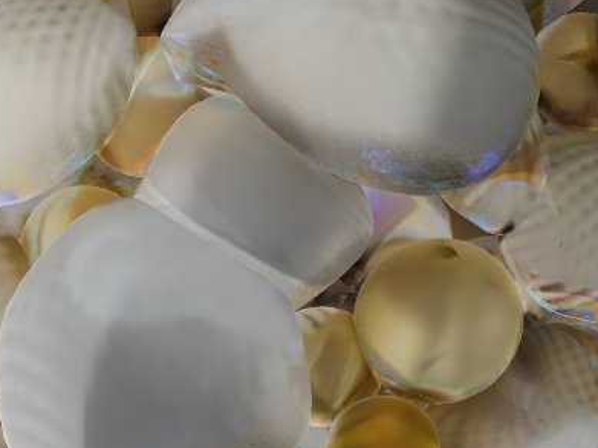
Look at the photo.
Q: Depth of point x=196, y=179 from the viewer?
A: 136 millimetres
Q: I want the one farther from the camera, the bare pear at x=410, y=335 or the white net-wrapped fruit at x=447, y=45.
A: The bare pear
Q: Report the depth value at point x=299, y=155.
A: 148 millimetres
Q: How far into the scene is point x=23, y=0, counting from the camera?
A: 133 millimetres
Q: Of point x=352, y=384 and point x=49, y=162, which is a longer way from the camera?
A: Point x=352, y=384
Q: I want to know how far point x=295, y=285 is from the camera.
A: 148 millimetres
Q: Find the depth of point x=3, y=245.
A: 166 millimetres
